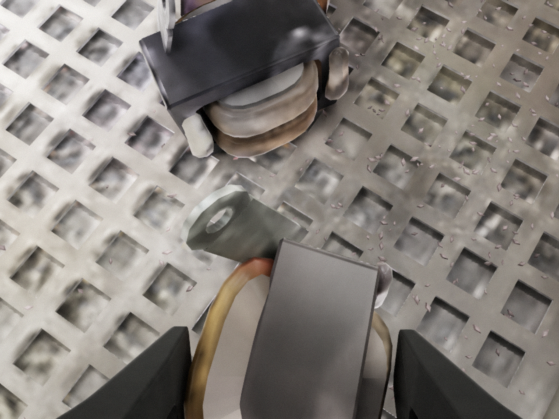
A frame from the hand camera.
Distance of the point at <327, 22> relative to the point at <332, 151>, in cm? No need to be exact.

4

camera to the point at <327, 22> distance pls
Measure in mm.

155

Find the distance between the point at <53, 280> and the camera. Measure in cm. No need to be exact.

17

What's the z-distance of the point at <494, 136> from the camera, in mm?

182

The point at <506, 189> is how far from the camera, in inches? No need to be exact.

7

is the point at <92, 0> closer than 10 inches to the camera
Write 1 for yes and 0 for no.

1

